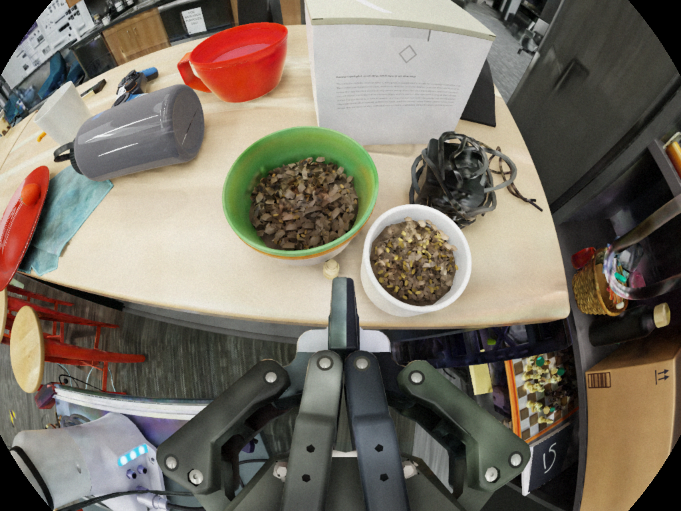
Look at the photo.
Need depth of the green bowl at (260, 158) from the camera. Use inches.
around 8.5 inches
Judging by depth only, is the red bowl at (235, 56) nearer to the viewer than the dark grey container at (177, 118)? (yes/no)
no
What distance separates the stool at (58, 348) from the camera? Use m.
around 0.526 metres
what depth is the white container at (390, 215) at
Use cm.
around 19.1 centimetres
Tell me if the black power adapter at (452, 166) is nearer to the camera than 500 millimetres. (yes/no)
yes
